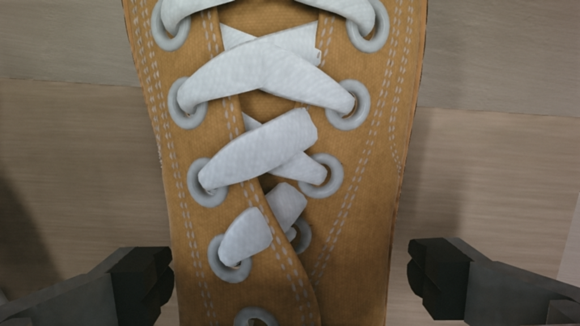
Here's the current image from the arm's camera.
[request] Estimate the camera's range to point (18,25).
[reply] about 251 mm
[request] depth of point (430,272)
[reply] about 76 mm
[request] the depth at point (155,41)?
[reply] about 61 mm
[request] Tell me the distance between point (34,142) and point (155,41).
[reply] about 89 mm
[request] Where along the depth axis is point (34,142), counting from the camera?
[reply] about 109 mm
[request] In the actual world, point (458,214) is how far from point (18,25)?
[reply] about 383 mm
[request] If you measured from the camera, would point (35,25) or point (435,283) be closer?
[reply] point (435,283)
